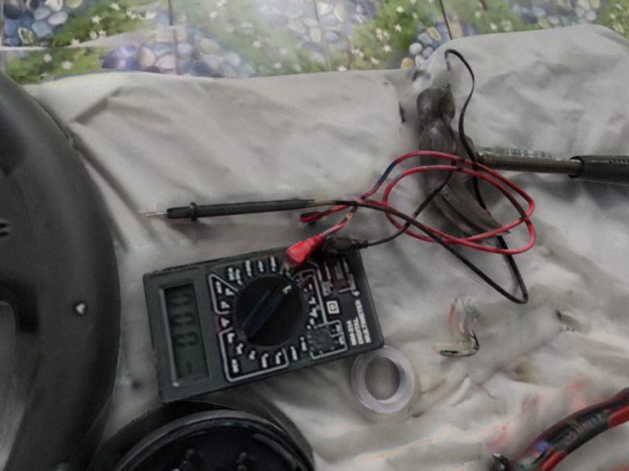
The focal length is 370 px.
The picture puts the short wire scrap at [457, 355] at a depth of 0.25 m.
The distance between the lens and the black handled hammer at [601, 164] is 0.30 m.
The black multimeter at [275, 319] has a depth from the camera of 0.21 m.
